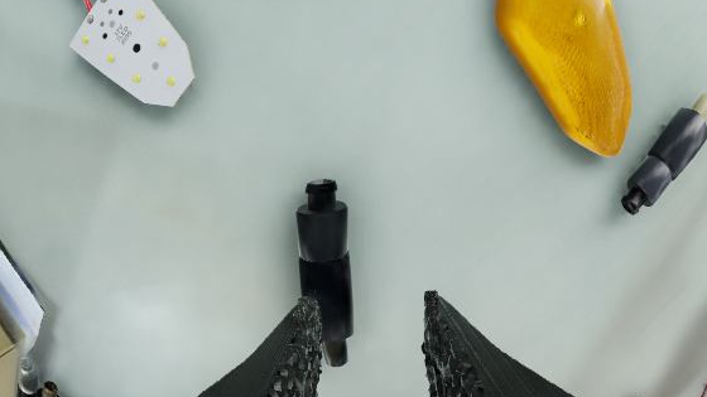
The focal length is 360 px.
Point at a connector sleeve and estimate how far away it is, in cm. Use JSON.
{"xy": [314, 256], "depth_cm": 10.7}
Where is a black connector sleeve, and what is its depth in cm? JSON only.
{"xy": [672, 144], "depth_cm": 10.4}
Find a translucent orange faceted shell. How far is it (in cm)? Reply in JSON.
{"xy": [566, 32], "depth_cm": 9.1}
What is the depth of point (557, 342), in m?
0.145
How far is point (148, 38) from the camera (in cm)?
9.3
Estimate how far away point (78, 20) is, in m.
0.093
